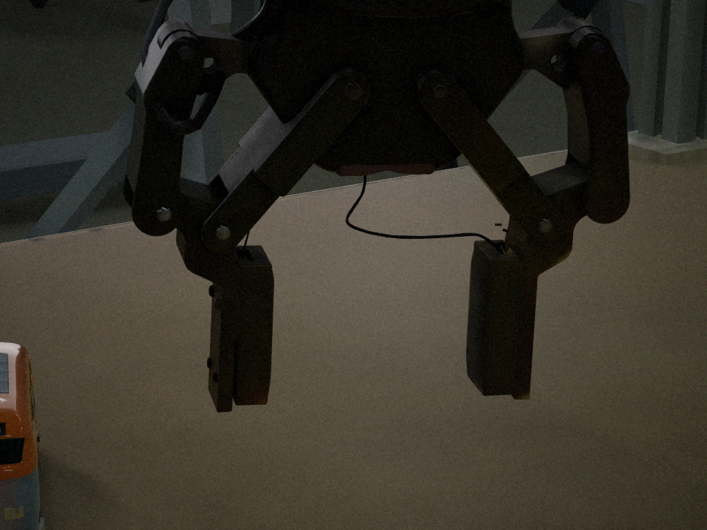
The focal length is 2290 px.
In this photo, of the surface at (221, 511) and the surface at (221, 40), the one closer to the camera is the surface at (221, 40).
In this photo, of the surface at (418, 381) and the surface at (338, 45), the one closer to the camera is the surface at (338, 45).
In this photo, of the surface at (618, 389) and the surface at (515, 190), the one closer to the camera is the surface at (515, 190).
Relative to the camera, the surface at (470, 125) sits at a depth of 68.3 centimeters.
